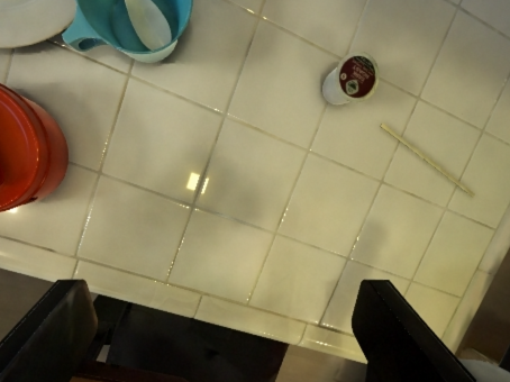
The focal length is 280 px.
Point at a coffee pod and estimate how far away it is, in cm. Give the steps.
Position in the image: (344, 80)
Edges: (336, 67), (370, 96)
Span in the image = sqrt((370 - 336)^2 + (96 - 67)^2) = 45 px
Real span ≈ 4.9 cm
Depth = focal length * real span / span in the image = 280 * 4.9 / 45 = 30.5 cm
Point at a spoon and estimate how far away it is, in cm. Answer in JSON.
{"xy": [157, 37], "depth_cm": 28.9}
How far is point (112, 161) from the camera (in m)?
0.316
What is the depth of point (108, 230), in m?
0.330
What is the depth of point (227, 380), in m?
1.069
